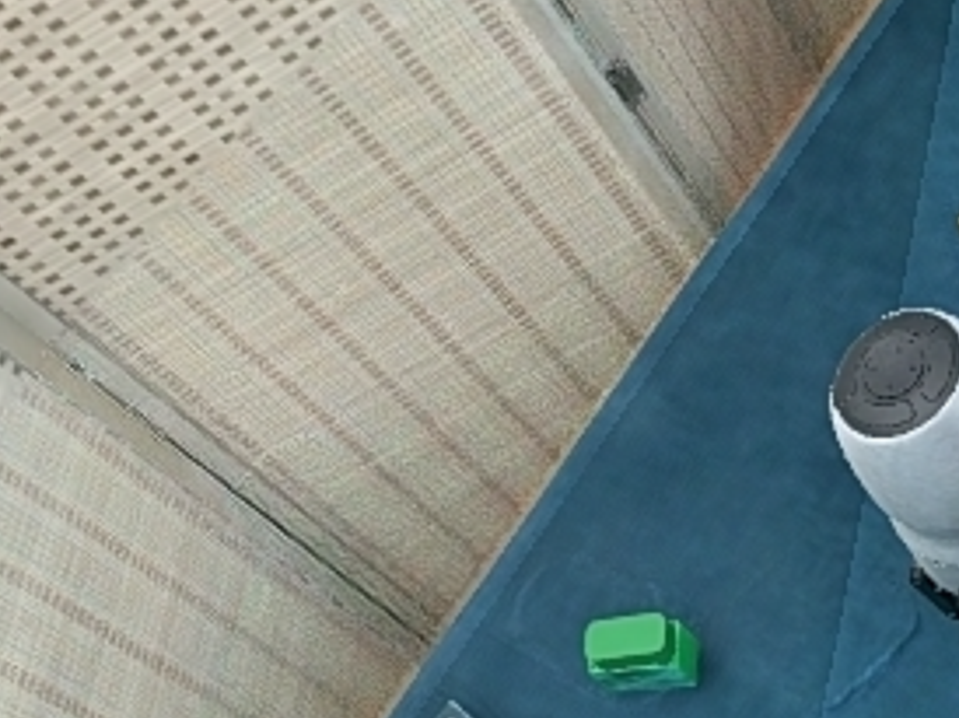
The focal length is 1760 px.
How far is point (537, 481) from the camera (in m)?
1.670
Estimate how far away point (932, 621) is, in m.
1.133
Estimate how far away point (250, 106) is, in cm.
126.9
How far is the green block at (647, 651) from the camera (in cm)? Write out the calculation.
Physical span ≈ 7.7 cm
Edge pixels: (588, 656), (699, 647)
Span in pixels = √((699 - 588)² + (656 - 647)²) = 111 px
Distance from the camera = focal length · physical span / span in pixels = 1760 · 7.7 / 111 = 122.1 cm
